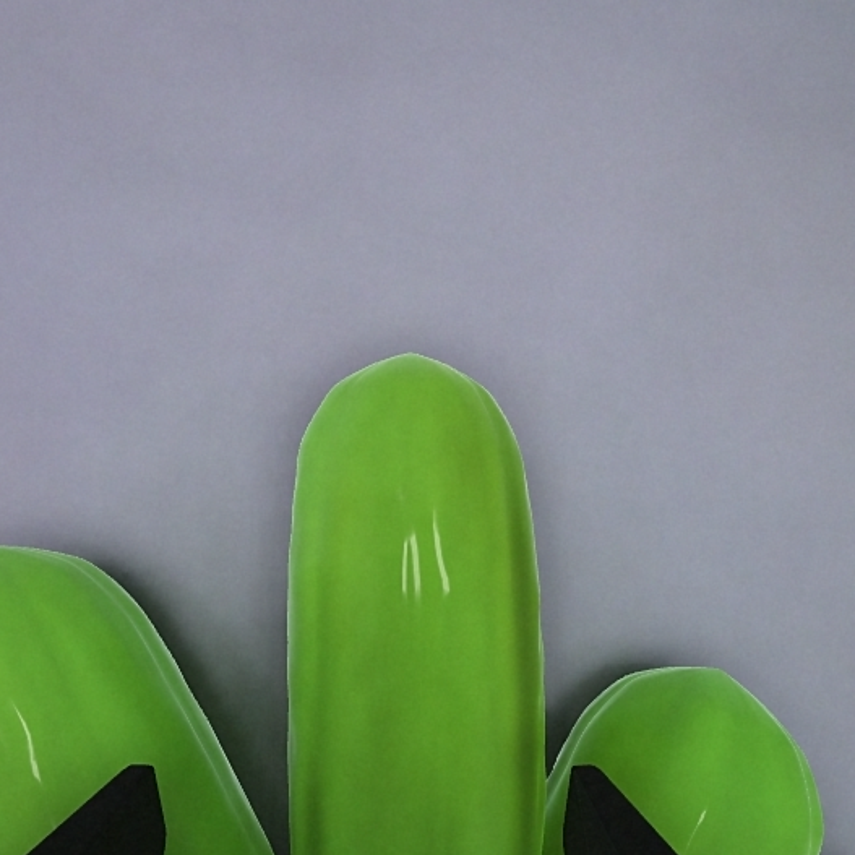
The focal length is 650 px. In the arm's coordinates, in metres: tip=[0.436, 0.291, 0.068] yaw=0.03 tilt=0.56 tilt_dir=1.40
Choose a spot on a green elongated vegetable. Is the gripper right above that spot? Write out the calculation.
Green elongated vegetable: at (437, 469)
Going straight down, the gripper lands at: (355, 754)
Gap right in the picture ≈ 0.012 m
Gap up in the picture ≈ 0.045 m
Picture right, in the arm's axes = (cos(yaw), sin(yaw)) = (cos(0.03), sin(0.03)) = (1.000, 0.030)
Picture up, in the arm's axes = (-sin(yaw), cos(yaw)) = (-0.030, 1.000)
Move = gap right × picture right + gap up × picture up = 0.012 × (1.000, 0.030) + 0.045 × (-0.030, 1.000) = (0.011, 0.045) m
Target = tip + move = (0.436, 0.291) + (0.011, 0.045) = (0.447, 0.336) m
Length of the move = √(0.011² + 0.045²) = 0.046 m
Lined up (within 0.02 m)? 0.046 ≥ 0.02, so no
